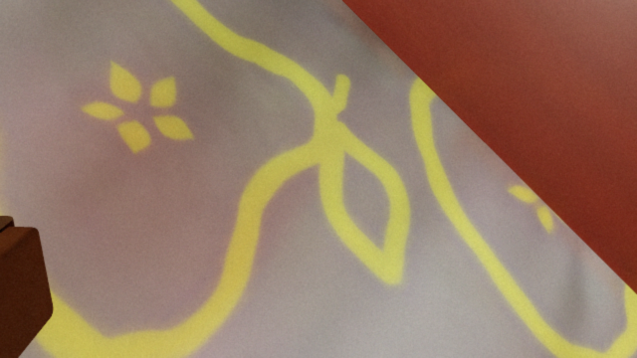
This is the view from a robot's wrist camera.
Operator: Range to the spot at pixel x=28, y=331 in centimeters? No need to be exact. Write numbers in words.
Robot: Six centimetres.
Operator: Straight-line distance, the spot at pixel x=540, y=95 to the spot at pixel x=459, y=40 in centimeters? No need to be exact. Write numbers in words.
Robot: Five centimetres.
Operator: For the spot at pixel x=459, y=40 and the spot at pixel x=33, y=324, how much farther from the camera is the first in centimeters? No need to be exact. Write numbers in words.
Robot: Twenty-three centimetres.
Operator: Quick one: depth of the spot at pixel x=36, y=262 in centimeters? No need to be exact. Write numbers in words.
Robot: Six centimetres.
Operator: Work out how far the spot at pixel x=540, y=95 is from the camera's viewpoint. Report lengths in centimeters. No need to be exact. Write numbers in words.
Robot: Twenty-nine centimetres.
Operator: depth of the spot at pixel x=579, y=198
Report lengths in centimeters. No need to be exact. Write numbers in words.
Robot: Thirty-one centimetres.
Operator: Calculate the distance from the spot at pixel x=451, y=93 to the spot at pixel x=33, y=324. Report lengths in centimeters. No need to be exact. Write numbers in words.
Robot: Twenty-nine centimetres.
